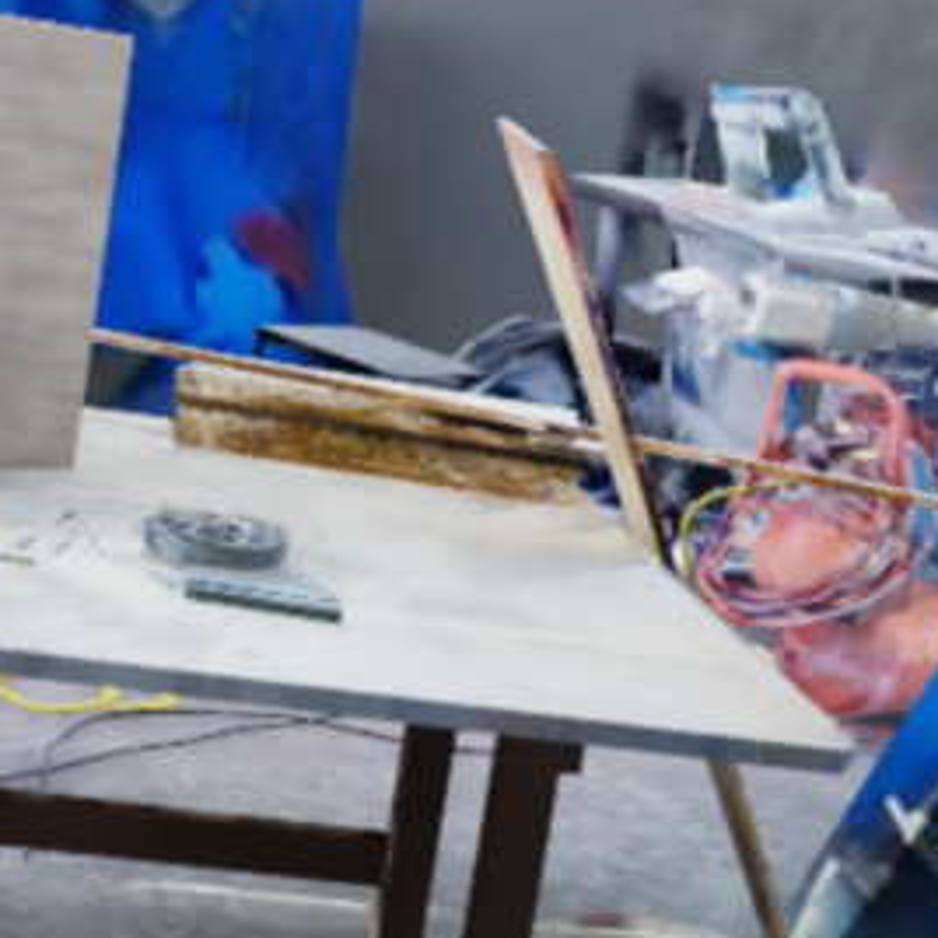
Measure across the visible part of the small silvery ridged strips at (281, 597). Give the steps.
Actual size ≈ 12.9 cm
Edges: (172, 579), (342, 608)
Size in the image = √((342 − 172)² + (608 − 579)²) = 172 px
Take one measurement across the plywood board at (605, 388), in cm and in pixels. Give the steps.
Actual size ≈ 41.9 cm
Edges: (522, 133), (663, 563)
Size in the image = √((663 − 522)² + (563 − 133)²) = 453 px
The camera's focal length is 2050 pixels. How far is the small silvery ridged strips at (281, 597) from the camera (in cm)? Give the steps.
Depth = focal length × actual size ÷ size in the image = 2050 × 12.9 ÷ 172 = 153.8 cm
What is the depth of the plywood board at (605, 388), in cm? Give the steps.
Depth = focal length × actual size ÷ size in the image = 2050 × 41.9 ÷ 453 = 189.6 cm
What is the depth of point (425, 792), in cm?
200.4
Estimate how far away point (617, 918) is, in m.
2.420
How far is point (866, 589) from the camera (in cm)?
326.8
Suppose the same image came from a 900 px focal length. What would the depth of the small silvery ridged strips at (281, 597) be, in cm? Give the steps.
Depth = focal length × actual size ÷ size in the image = 900 × 12.9 ÷ 172 = 67.5 cm
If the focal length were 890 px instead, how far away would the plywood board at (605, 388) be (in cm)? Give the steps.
Depth = focal length × actual size ÷ size in the image = 890 × 41.9 ÷ 453 = 82.3 cm
